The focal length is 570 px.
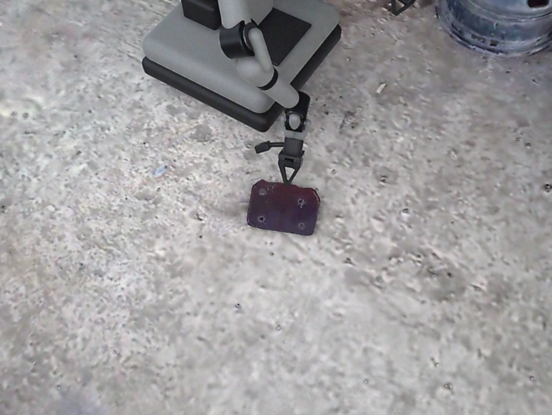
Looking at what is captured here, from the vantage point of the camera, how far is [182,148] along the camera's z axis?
5.905 feet

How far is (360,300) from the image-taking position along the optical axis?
154.7 cm

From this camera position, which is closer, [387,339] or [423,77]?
[387,339]

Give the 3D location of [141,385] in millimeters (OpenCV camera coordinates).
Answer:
(-344, 454, 1441)

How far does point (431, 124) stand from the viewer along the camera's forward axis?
1.834m

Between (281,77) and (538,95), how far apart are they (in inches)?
37.89

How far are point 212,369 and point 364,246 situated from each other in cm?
54.4

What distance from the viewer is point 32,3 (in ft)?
6.997

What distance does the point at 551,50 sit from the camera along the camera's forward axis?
6.506 feet

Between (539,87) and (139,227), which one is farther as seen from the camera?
(539,87)

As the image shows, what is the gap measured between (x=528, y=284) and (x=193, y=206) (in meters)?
0.971

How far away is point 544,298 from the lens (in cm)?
154.5

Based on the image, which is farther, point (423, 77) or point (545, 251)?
point (423, 77)

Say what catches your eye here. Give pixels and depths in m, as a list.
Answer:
- dark maroon metal plate [277, 214]: 1.663 m

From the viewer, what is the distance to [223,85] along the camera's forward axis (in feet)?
5.529

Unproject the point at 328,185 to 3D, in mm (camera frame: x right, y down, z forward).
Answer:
(159, -68, 1728)

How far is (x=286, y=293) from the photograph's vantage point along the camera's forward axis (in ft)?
5.116

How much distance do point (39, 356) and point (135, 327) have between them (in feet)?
0.844
